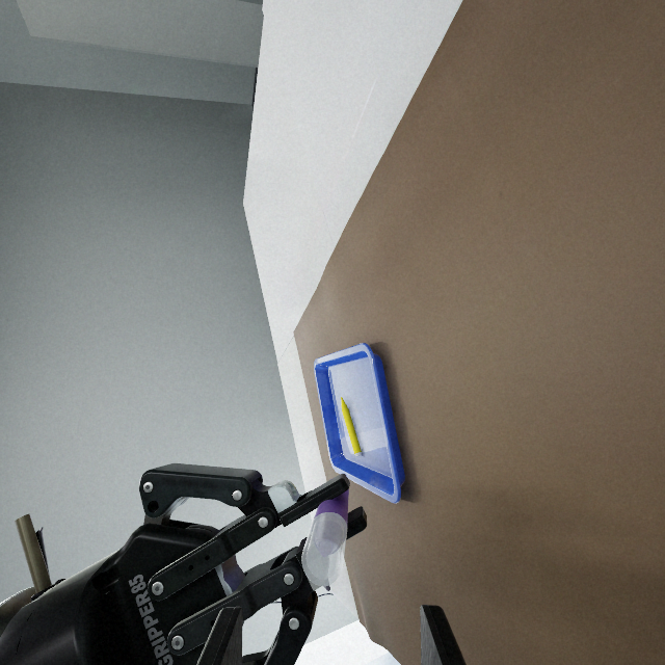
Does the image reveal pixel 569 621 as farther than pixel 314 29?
No

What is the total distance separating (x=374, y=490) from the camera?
0.647 metres

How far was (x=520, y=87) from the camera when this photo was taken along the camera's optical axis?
12.44 inches

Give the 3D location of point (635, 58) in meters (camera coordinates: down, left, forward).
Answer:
(-0.179, -0.198, 0.238)

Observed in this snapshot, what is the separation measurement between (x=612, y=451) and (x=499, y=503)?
0.160 metres

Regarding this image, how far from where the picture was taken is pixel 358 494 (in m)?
0.800

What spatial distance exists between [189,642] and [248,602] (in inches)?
1.25

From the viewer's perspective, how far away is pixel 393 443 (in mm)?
592

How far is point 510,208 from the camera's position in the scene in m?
0.341

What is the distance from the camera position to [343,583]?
1.005 m

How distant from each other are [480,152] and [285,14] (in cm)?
76.7

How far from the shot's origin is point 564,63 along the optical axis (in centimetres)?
27.9

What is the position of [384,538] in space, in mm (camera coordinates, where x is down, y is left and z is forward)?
(400, -102, 704)

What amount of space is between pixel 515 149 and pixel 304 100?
2.027ft

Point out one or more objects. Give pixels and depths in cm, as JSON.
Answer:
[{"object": "blue tray", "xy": [378, 459], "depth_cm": 67.8}, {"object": "purple pen", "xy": [341, 504], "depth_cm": 17.7}]

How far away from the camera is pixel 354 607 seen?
93.8 centimetres

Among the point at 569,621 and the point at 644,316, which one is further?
the point at 569,621

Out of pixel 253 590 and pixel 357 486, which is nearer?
pixel 253 590
